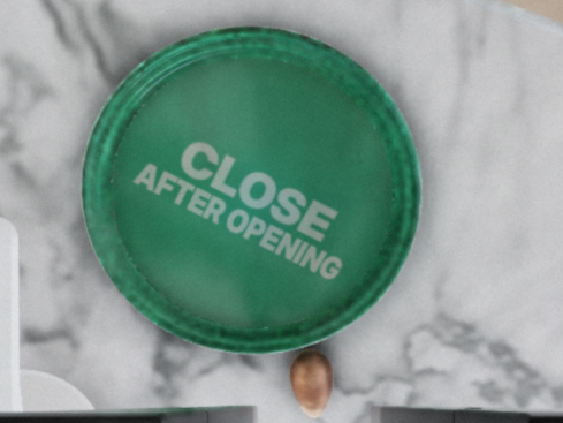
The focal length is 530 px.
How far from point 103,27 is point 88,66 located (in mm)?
10

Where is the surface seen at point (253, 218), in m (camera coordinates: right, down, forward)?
(-0.007, 0.002, 0.140)

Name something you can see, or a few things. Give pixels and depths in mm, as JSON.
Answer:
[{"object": "almond", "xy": [307, 378], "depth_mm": 150}, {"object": "green lid", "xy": [298, 189], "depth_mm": 137}]

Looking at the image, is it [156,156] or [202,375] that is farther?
[202,375]

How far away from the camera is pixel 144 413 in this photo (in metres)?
0.063

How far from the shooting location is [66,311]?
154 mm

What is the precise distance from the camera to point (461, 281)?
14.9 centimetres

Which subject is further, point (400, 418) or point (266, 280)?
point (266, 280)

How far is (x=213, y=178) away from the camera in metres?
0.137

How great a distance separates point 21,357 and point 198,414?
0.107 meters

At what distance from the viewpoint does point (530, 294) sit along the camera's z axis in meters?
0.149

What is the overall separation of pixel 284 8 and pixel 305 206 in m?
0.049

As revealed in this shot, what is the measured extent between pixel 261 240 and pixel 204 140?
30 millimetres

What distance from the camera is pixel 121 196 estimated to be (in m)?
0.139

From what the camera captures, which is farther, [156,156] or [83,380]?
[83,380]

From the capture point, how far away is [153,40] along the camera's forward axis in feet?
0.433

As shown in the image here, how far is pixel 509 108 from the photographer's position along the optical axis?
0.135m

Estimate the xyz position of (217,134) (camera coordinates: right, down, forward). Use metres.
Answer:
(-0.016, -0.019, 0.134)
